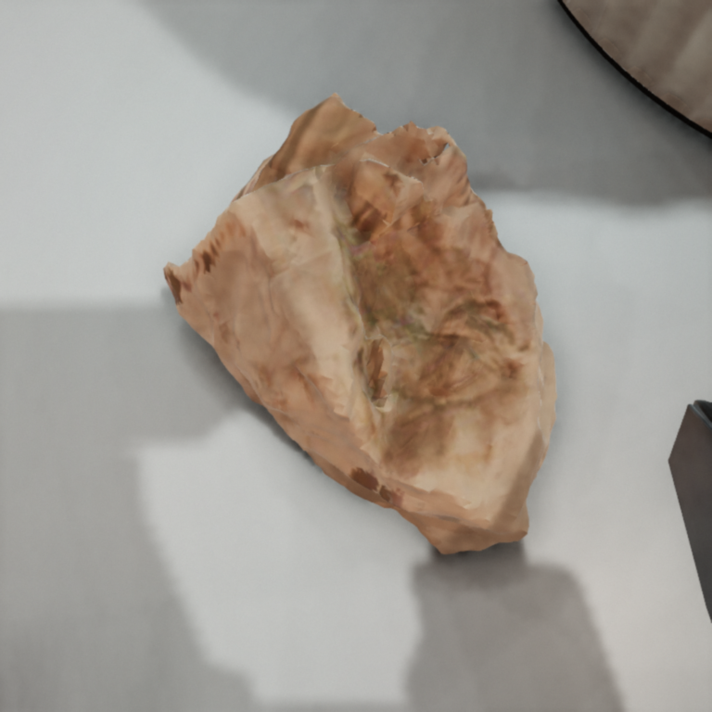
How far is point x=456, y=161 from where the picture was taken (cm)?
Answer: 10.0 cm
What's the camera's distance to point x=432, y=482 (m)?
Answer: 0.101 m
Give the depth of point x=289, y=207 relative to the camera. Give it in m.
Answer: 0.095 m
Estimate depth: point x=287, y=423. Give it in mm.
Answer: 118 mm
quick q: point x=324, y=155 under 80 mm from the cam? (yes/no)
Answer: no
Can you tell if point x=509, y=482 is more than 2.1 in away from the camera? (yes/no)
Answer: yes
